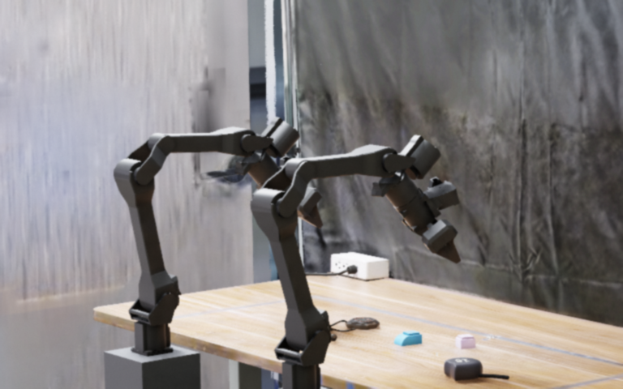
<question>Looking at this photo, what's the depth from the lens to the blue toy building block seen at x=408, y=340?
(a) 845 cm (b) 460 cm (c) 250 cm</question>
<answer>b</answer>
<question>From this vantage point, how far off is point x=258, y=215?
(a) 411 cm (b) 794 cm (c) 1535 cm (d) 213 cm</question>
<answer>a</answer>
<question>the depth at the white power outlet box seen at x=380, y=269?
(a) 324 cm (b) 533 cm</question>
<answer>b</answer>
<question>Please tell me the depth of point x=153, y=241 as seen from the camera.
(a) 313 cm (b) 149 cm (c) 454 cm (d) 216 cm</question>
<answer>c</answer>
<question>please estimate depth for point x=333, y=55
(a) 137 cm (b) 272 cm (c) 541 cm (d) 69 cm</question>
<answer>c</answer>
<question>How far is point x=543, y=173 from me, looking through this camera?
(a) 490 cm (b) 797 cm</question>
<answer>a</answer>
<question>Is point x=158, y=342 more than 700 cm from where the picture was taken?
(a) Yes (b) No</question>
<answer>b</answer>
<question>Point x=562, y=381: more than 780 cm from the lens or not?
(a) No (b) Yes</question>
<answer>a</answer>
